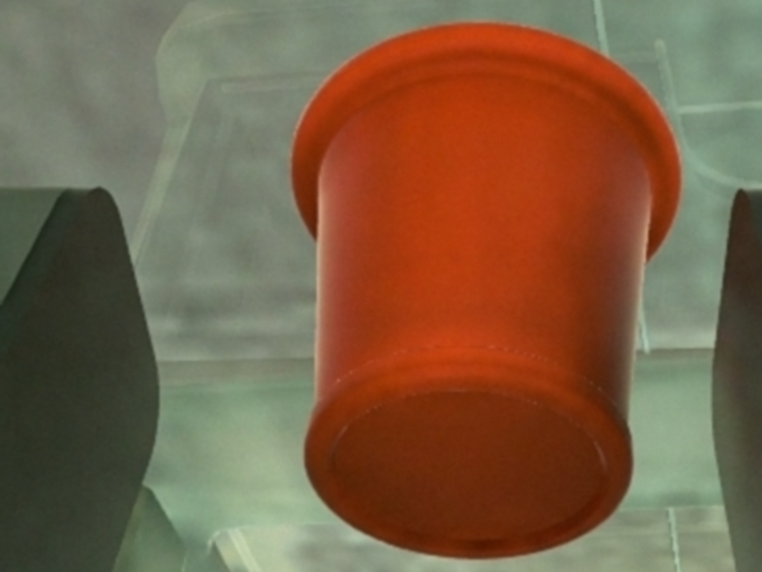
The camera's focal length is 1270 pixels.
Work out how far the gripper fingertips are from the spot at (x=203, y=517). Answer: The spot at (x=203, y=517) is located 7.2 cm from the end effector's fingertips.
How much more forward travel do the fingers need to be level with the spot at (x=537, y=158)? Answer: Looking down the gripper's axis, the fingertips are behind the spot at (x=537, y=158) by 1.2 cm.
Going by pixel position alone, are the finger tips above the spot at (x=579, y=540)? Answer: Yes.
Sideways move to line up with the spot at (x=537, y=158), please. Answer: I need to move sideways to line up with the spot at (x=537, y=158), and the move is 0.7 cm to the right.
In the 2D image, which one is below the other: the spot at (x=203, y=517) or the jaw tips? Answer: The spot at (x=203, y=517) appears below the jaw tips in the 2D image.
